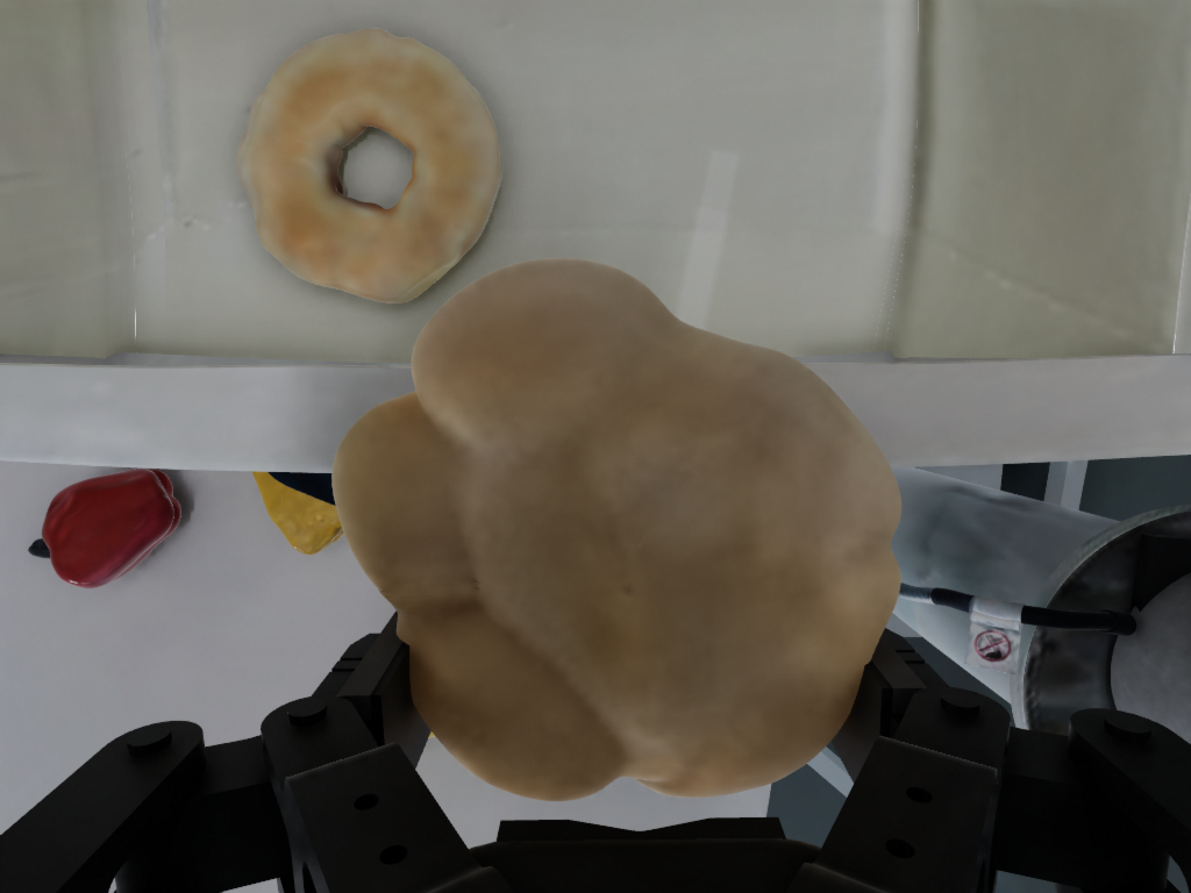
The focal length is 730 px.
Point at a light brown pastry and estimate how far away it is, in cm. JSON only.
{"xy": [557, 461], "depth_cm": 10.7}
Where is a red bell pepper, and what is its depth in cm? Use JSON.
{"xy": [142, 512], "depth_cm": 44.0}
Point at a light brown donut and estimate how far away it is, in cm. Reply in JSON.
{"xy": [323, 73], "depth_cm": 28.4}
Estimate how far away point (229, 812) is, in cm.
9.4
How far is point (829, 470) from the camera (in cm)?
10.4
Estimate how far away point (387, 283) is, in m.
0.290
